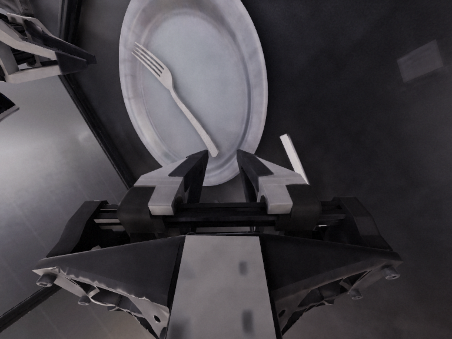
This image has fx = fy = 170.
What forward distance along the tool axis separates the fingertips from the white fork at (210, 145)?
Around 7.5 cm forward.
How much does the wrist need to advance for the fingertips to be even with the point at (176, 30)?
Close to 13.4 cm.
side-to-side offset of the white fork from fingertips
Best guess: 1.7 cm left.
